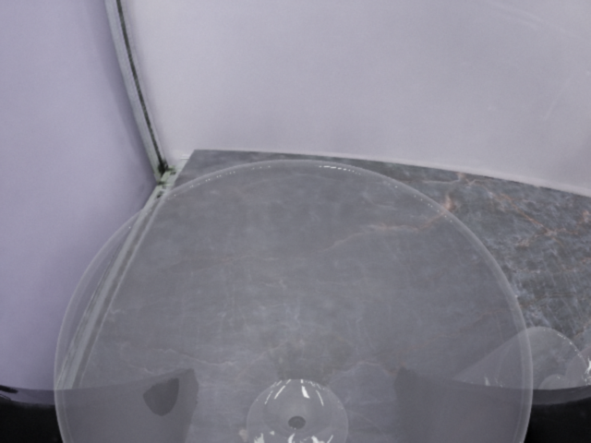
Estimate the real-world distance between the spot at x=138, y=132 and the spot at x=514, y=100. Around 19.9 inches, point to point.
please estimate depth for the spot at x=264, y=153 Maybe 15.6 inches.
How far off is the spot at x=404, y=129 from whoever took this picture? Roughly 14.5 inches.
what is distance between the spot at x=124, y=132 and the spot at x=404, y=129 Looks like 14.2 inches.
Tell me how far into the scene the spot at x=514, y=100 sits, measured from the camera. It's roughly 11.9 inches from the lens.
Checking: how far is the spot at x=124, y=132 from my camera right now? Its depth is about 13.1 inches.
